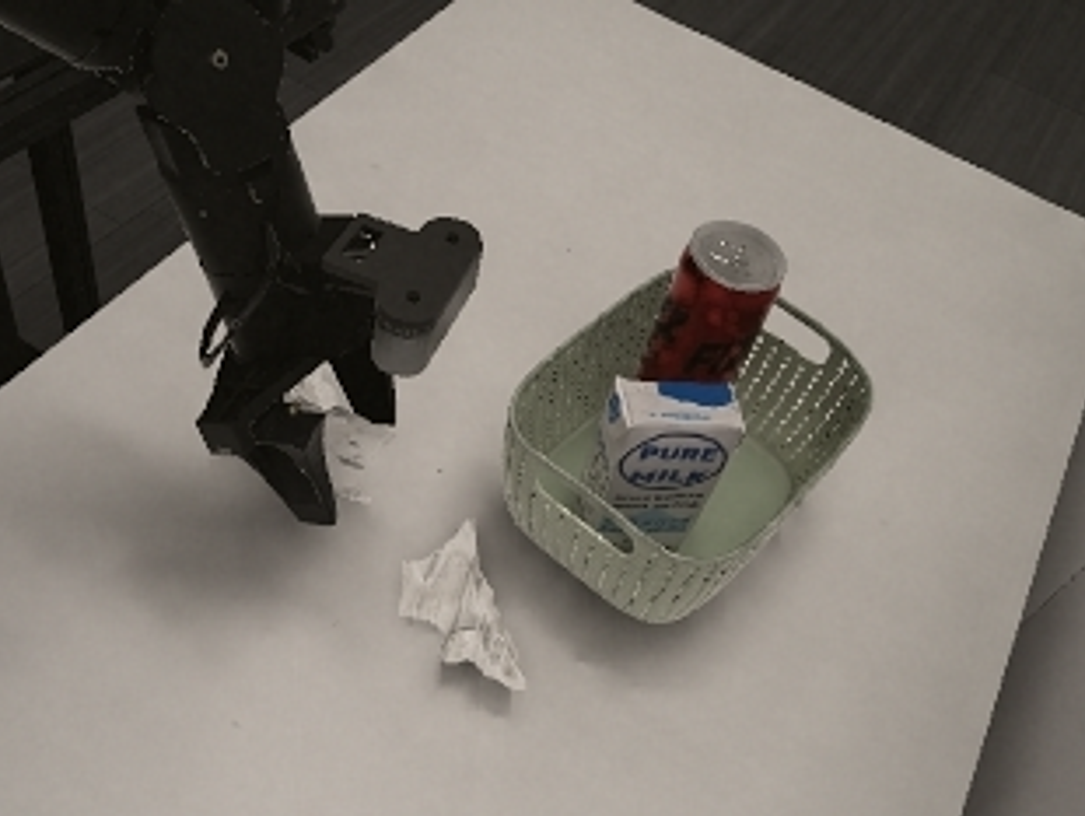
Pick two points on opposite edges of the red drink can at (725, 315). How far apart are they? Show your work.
Physical size ~ 5.6 cm
Endpoints: (665, 291), (759, 329)
Size in pixels = sqrt((759 - 665)**2 + (329 - 291)**2) = 101 px
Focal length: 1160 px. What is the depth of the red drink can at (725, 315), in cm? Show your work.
Distance from the camera = focal length * physical size / size in pixels = 1160 * 5.6 / 101 = 64.3 cm
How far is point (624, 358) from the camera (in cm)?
72.7
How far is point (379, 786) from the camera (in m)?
0.566
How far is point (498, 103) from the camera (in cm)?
92.3
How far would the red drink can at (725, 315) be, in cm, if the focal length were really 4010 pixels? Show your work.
Distance from the camera = focal length * physical size / size in pixels = 4010 * 5.6 / 101 = 222.3 cm
